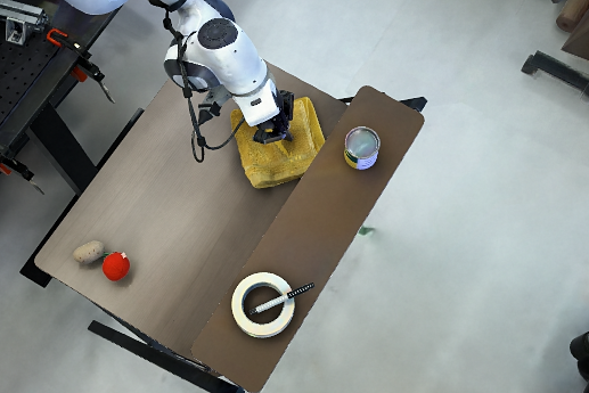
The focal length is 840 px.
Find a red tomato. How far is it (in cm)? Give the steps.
Location: (115, 267)
Endpoints: (115, 251), (117, 281)
Apparent size = √((117 − 115)² + (281 − 251)²) = 30 px
Physical size ≈ 5.7 cm
Depth = focal length × physical size / apparent size = 840 × 5.7 / 30 = 159.6 cm
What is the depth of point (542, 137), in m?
2.565
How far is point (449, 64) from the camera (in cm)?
265.0
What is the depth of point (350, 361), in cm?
232.4
